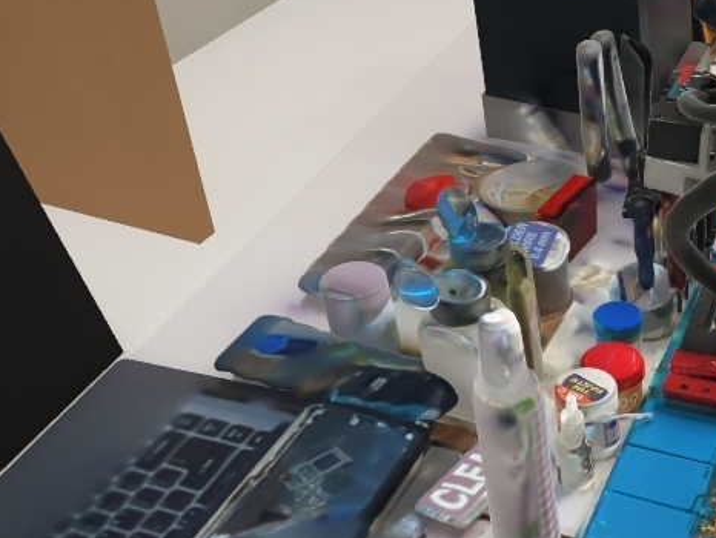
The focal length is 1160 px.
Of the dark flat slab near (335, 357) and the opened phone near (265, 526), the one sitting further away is the dark flat slab.
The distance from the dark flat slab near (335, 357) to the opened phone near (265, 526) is 14.4 centimeters.
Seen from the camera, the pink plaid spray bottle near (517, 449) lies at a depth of 55.8 centimeters.
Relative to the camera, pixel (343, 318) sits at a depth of 76.7 centimeters.
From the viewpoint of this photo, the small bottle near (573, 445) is 65.1 centimeters away.
